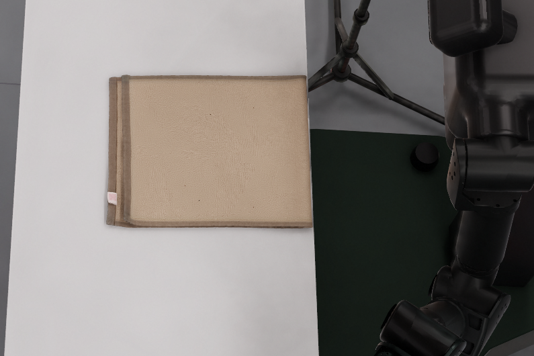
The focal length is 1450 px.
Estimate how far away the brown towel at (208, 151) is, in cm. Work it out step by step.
True size ~ 40.7 cm
Edges: (108, 151), (309, 151)
Size in pixels = 309 - 108 = 201 px
Depth = focal length * true size / size in pixels = 1450 * 40.7 / 201 = 293.6 cm
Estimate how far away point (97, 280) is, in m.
2.811
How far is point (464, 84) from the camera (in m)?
2.419
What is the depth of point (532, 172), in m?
2.364
